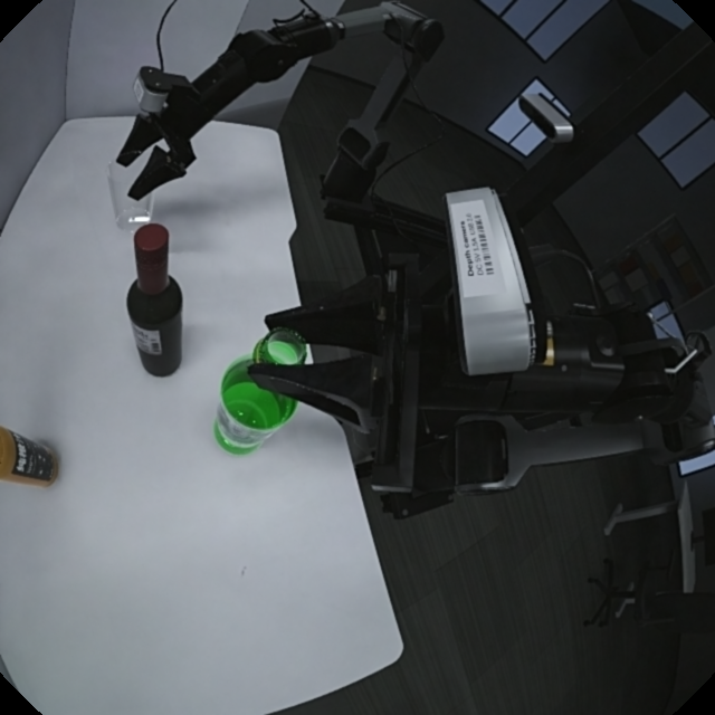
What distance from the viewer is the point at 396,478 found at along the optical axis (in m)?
0.139

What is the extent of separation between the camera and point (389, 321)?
182 mm

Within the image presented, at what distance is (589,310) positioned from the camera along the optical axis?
0.526 feet

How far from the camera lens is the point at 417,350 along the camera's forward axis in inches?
5.88

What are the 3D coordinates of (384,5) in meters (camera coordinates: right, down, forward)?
(0.040, -0.510, 0.276)

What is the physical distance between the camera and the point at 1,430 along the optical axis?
164 mm

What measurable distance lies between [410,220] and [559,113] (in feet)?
2.012

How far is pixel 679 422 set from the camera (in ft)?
0.748

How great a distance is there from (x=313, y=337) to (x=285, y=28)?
38.1 cm

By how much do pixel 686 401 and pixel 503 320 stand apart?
8.54 inches

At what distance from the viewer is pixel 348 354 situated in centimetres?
113.3

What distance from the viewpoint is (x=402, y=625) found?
1048mm

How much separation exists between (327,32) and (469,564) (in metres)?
1.845

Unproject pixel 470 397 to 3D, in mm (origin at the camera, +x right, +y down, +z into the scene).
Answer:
(56, 20, 155)

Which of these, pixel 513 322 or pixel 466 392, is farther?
pixel 466 392

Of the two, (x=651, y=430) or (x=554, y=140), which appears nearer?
(x=554, y=140)

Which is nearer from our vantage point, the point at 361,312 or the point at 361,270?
the point at 361,312
